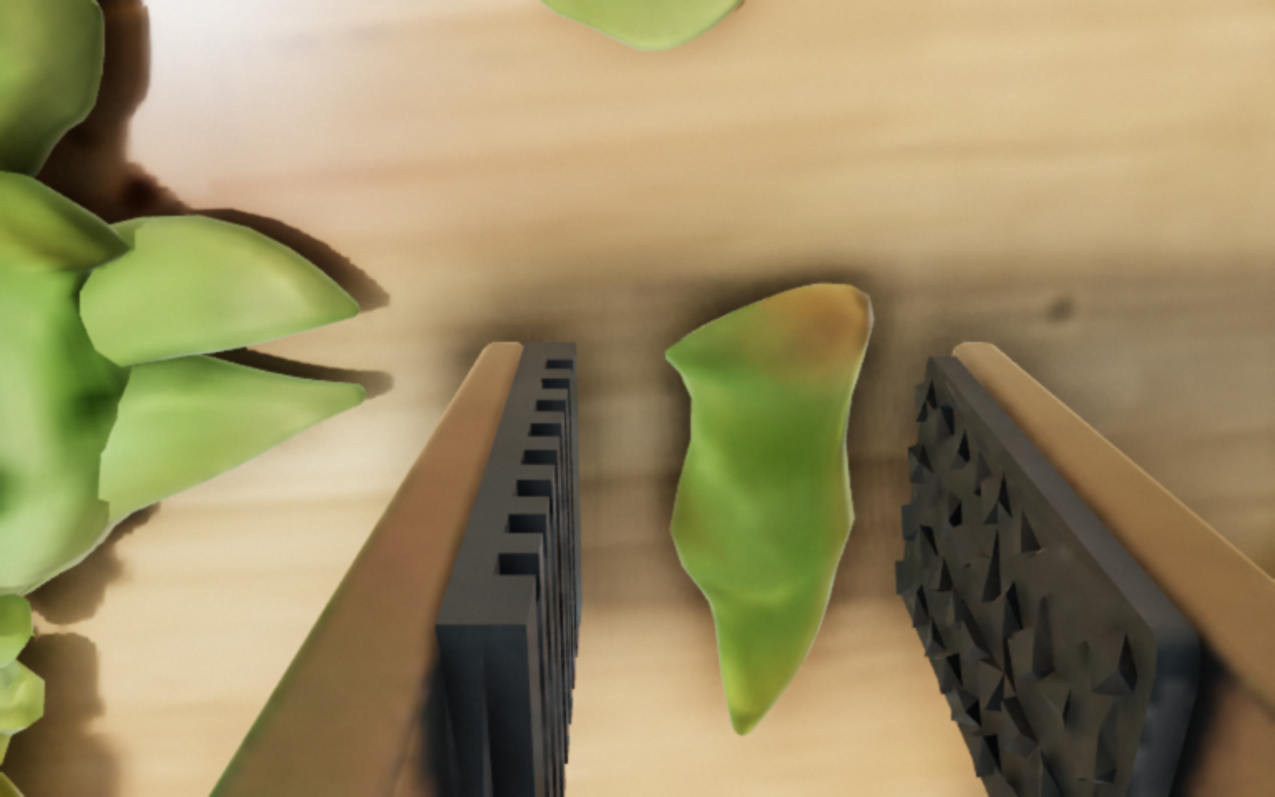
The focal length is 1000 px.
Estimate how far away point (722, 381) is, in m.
0.081
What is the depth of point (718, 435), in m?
0.086
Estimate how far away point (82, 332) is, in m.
0.079
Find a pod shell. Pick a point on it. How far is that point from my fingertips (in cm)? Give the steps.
Where the fingertips would meet: at (734, 478), depth ≈ 8.4 cm
Pod shell: at (756, 462), depth ≈ 8.5 cm
Ahead = object depth - fingertip depth = 8.5 - 8.4 = 0.1 cm
Right of the fingertips ≈ 0.2 cm
Down from the fingertips ≈ -0.1 cm
Distance = sqrt(ahead^2 + right^2 + down^2) = sqrt(0.1^2 + 0.2^2 + (-0.1)^2) = 0.2 cm
